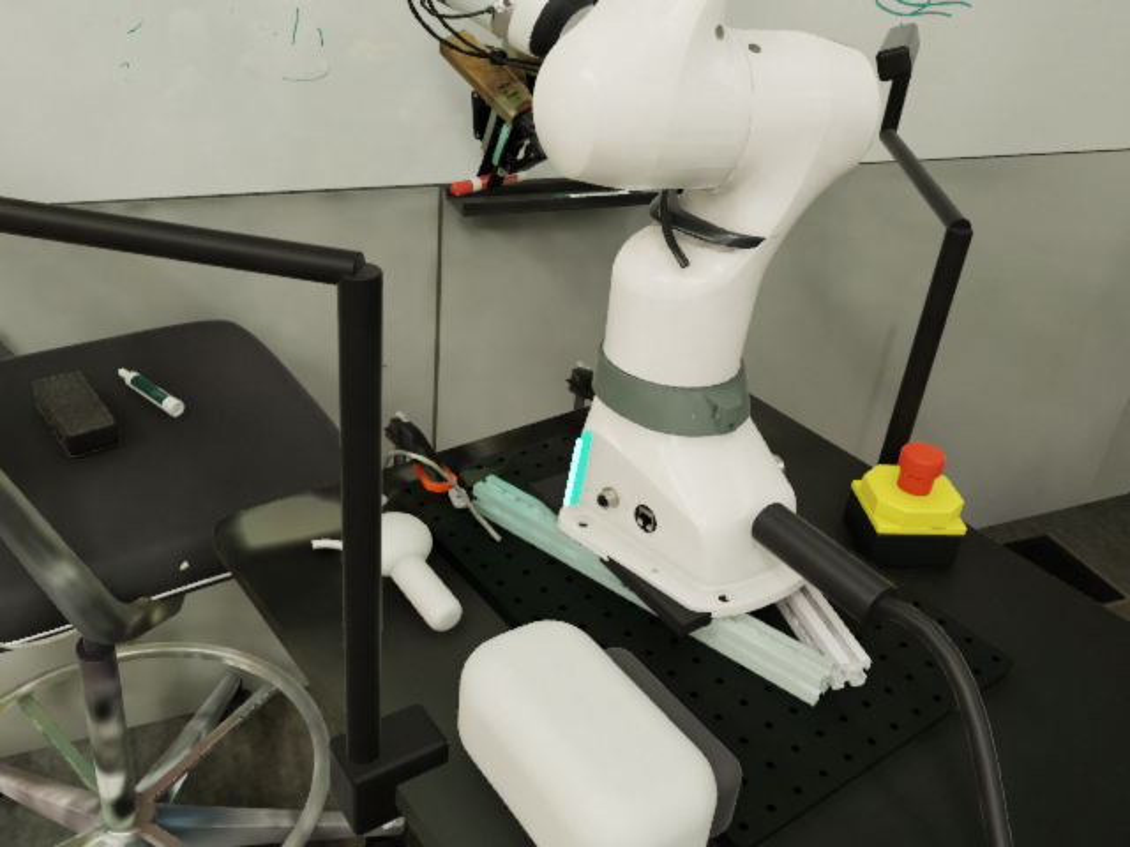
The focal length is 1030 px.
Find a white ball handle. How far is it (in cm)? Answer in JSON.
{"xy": [438, 606], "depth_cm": 77.1}
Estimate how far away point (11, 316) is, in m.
1.304
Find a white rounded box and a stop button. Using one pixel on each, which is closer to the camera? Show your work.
White rounded box: at (634, 763), depth ≈ 58.4 cm
Stop button: at (892, 530), depth ≈ 88.1 cm
Depths: 58.4 < 88.1
Answer: white rounded box
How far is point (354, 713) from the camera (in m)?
0.629
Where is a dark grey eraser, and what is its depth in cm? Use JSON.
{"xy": [60, 392], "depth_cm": 110.7}
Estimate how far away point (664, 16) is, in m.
0.645
